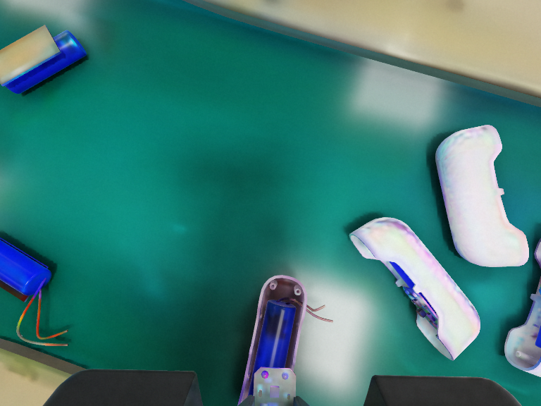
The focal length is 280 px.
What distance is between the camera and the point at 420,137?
0.683 feet

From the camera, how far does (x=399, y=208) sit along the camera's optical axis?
0.200 m

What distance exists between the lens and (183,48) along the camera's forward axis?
222 millimetres

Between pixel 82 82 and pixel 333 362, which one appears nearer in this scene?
pixel 333 362

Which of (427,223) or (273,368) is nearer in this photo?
(273,368)

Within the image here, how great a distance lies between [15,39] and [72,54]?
0.206 feet

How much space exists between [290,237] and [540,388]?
0.607 feet

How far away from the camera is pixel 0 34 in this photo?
227mm

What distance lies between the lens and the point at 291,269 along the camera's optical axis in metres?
0.195

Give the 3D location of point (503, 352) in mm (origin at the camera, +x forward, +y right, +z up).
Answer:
(185, 152, -97)

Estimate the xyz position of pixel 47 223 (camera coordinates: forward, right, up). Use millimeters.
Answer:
(203, -159, -15)

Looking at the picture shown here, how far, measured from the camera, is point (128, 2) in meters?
0.229

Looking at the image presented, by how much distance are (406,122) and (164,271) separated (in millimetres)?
205

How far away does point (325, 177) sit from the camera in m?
0.205

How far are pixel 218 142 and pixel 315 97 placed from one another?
8.1cm

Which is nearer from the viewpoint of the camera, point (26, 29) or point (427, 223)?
point (427, 223)

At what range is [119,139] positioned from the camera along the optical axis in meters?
0.212

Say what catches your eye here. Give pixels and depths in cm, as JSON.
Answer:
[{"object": "assembled shell", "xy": [406, 254], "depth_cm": 16.8}, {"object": "blue battery", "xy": [18, 274], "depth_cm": 17.8}]
